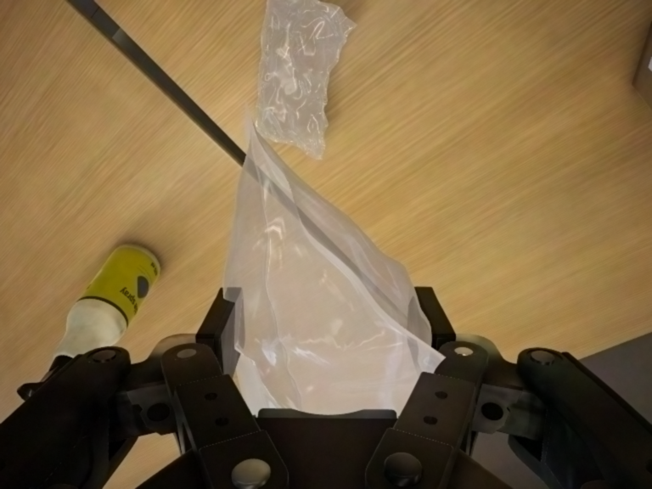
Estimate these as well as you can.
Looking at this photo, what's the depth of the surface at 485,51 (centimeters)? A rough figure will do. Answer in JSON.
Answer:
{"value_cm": 54}
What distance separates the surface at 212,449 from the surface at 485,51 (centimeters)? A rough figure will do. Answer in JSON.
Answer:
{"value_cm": 53}
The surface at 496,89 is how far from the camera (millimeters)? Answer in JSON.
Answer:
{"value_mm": 562}
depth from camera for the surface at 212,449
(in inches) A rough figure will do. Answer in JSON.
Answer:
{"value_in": 4}
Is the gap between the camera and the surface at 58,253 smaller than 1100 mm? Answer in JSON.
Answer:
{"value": true}
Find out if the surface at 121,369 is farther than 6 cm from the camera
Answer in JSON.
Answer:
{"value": true}
